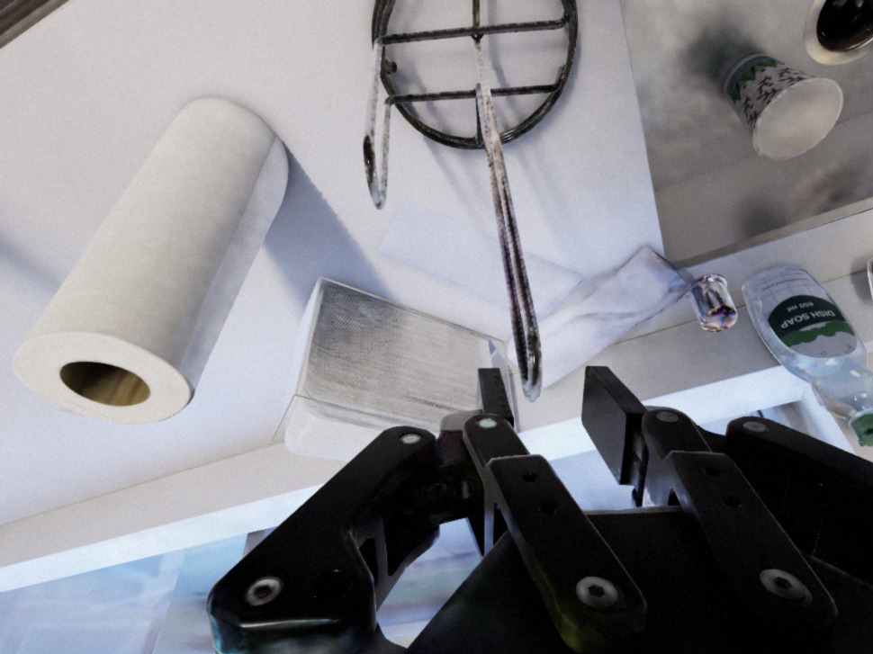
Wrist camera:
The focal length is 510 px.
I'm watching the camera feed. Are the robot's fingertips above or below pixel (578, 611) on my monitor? The robot's fingertips appear above pixel (578, 611) in the picture.
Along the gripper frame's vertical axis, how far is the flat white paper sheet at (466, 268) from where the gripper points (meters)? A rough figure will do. Move the gripper 0.04 meters down.
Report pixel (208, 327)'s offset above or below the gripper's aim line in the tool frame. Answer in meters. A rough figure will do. You'd move 0.02 meters down.
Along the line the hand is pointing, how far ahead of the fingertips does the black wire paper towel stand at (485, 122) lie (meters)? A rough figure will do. Approx. 0.23 meters.
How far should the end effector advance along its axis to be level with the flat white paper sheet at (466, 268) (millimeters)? Still 439 millimeters.
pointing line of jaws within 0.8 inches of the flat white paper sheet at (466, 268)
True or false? False
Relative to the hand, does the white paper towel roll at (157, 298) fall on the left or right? Easy: left.
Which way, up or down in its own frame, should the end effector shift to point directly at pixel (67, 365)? You'd move down.
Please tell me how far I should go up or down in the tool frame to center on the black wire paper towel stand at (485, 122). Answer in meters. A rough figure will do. You'd move 0.10 meters up.
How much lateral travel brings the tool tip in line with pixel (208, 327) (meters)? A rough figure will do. Estimate: 0.18 meters to the left.
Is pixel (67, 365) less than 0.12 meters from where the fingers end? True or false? False
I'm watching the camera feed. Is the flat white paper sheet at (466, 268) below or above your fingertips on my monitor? In the picture, the flat white paper sheet at (466, 268) is above the fingertips.
